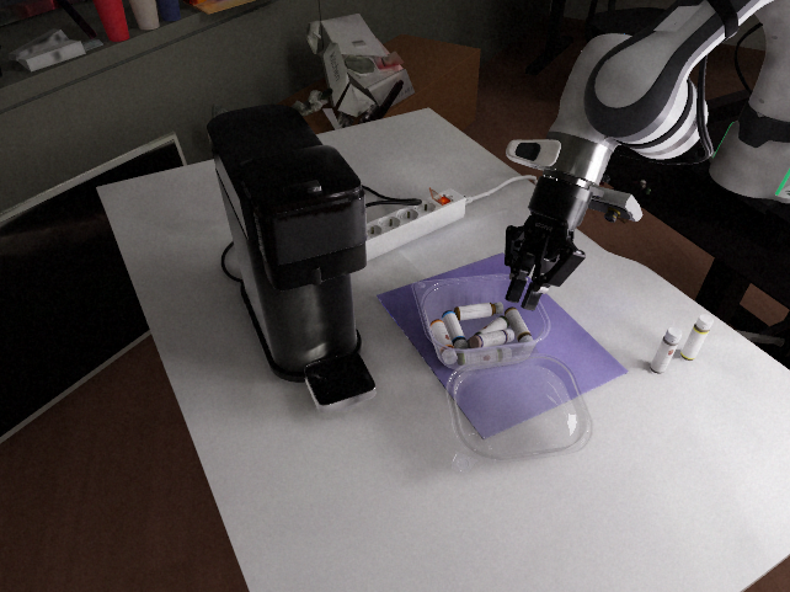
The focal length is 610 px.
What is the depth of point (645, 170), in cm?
131.0
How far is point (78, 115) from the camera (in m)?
1.590
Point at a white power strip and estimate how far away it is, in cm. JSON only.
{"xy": [404, 224], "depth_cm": 109.5}
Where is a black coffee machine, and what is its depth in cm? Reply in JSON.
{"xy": [308, 192], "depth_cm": 66.3}
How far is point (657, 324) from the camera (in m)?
0.985
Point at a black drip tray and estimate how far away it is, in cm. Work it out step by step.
Position in the image: (332, 363)
Edges: (312, 387), (365, 370)
Size in pixels = √((365 - 312)² + (387 - 370)²) = 56 px
Physical size ≈ 7.7 cm
Depth = focal length · physical size / size in pixels = 610 · 7.7 / 56 = 83.9 cm
